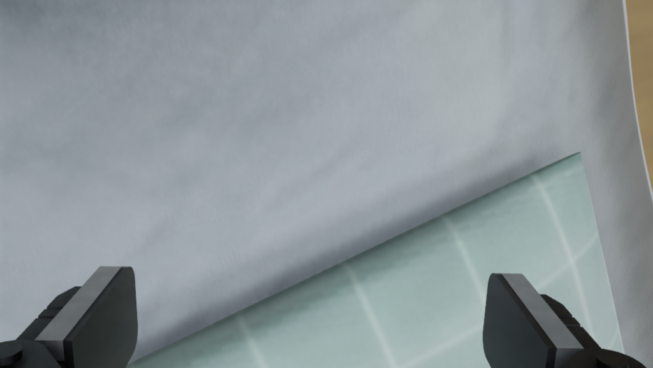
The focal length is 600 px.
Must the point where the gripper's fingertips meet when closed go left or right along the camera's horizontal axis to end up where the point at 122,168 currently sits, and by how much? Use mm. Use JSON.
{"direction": "left", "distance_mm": 134}

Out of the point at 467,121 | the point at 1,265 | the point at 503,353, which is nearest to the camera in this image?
the point at 503,353

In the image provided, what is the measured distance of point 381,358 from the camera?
40.8 cm

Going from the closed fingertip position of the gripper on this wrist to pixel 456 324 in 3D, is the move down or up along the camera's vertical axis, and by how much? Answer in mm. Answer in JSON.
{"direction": "down", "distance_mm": 70}

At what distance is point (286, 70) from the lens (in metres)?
0.42

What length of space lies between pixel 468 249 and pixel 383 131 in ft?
0.35

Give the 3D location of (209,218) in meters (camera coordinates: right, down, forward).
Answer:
(-0.084, 0.025, 0.431)

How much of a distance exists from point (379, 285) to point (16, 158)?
253mm

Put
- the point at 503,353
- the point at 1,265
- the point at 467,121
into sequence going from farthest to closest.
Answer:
1. the point at 467,121
2. the point at 1,265
3. the point at 503,353

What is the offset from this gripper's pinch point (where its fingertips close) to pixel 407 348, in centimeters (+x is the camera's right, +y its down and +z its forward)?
(5.9, 8.5, 26.0)

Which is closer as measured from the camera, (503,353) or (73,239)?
(503,353)

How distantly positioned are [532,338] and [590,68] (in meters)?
0.44

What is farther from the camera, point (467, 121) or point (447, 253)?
point (467, 121)

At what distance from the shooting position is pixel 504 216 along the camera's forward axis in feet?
1.44

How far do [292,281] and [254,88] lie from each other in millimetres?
151

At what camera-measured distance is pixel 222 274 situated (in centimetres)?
44.4

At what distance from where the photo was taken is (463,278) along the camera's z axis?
425 mm

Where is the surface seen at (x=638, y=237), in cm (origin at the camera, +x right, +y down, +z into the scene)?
(29.1, 5.0, 56.0)

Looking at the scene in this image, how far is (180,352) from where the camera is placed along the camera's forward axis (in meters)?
0.40

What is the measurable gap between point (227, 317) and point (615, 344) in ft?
1.04

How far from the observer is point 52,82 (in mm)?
379

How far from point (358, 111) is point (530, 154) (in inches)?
6.23

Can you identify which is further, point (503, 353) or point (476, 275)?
point (476, 275)

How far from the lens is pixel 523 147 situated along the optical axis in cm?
49.5

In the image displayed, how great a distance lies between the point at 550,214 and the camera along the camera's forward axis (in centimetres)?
44.8

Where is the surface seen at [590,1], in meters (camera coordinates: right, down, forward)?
(0.213, -0.147, 0.482)

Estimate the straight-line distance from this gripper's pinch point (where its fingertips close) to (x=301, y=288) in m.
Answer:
0.27
